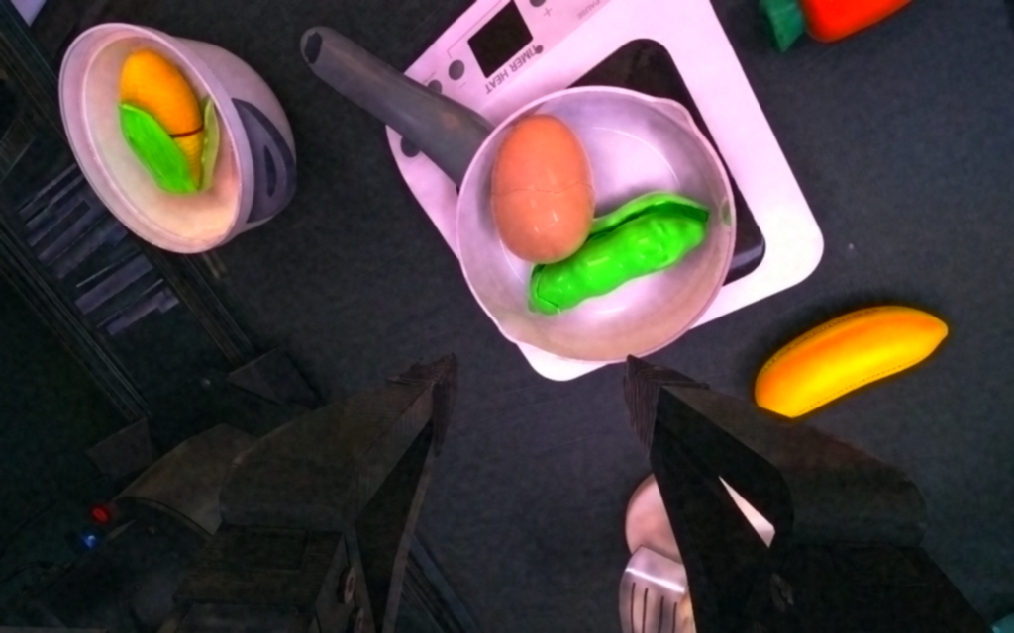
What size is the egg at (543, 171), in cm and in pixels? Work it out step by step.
Physical size ≈ 5.8 cm
Edge pixels: (543, 113), (543, 264)
Apparent size = 264 − 113 = 151 px
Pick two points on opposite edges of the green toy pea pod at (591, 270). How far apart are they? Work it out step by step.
Physical size ≈ 8.1 cm
Edge pixels: (527, 300), (699, 220)
Apparent size = √((699 − 527)² + (300 − 220)²) = 190 px
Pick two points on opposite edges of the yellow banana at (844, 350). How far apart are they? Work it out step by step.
Physical size ≈ 3.4 cm
Edge pixels: (831, 320), (861, 386)
Apparent size = √((861 − 831)² + (386 − 320)²) = 72 px
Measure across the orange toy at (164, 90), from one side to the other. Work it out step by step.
Physical size ≈ 3.0 cm
Edge pixels: (149, 113), (178, 71)
Apparent size = √((178 − 149)² + (113 − 71)²) = 51 px
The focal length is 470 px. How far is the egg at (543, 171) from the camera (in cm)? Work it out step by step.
Depth = focal length × physical size ÷ apparent size = 470 × 5.8 ÷ 151 = 18.1 cm
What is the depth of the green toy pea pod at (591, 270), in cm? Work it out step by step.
Depth = focal length × physical size ÷ apparent size = 470 × 8.1 ÷ 190 = 20.0 cm
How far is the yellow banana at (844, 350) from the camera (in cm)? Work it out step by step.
Depth = focal length × physical size ÷ apparent size = 470 × 3.4 ÷ 72 = 22.2 cm
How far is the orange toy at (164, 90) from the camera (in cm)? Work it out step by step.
Depth = focal length × physical size ÷ apparent size = 470 × 3.0 ÷ 51 = 27.6 cm
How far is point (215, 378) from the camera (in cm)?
34.2
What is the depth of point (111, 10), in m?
0.292
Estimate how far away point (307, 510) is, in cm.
7.1
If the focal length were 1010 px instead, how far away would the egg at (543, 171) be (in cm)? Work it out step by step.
Depth = focal length × physical size ÷ apparent size = 1010 × 5.8 ÷ 151 = 38.8 cm
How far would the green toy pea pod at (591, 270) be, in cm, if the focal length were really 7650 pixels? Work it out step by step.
Depth = focal length × physical size ÷ apparent size = 7650 × 8.1 ÷ 190 = 326.1 cm
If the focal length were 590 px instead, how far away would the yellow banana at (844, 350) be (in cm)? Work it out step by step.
Depth = focal length × physical size ÷ apparent size = 590 × 3.4 ÷ 72 = 27.9 cm
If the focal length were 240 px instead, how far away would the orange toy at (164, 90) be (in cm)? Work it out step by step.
Depth = focal length × physical size ÷ apparent size = 240 × 3.0 ÷ 51 = 14.1 cm
